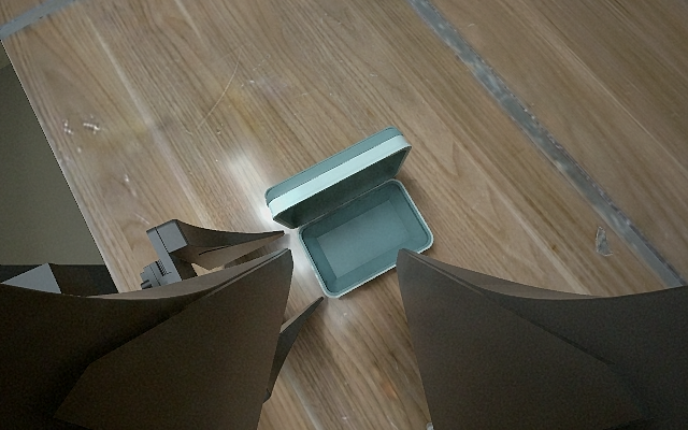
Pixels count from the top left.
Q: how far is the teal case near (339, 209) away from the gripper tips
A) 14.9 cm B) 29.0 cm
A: A
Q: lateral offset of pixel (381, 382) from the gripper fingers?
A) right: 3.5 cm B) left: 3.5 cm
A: A
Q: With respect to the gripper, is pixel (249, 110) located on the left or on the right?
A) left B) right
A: A
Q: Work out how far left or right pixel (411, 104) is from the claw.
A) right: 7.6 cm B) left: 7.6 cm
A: A
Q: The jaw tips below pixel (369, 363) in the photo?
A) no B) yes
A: A
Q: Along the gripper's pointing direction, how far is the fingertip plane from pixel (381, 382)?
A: 0.6 cm.
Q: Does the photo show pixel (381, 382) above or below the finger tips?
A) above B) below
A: B
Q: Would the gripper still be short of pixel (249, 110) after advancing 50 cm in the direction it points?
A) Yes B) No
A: B
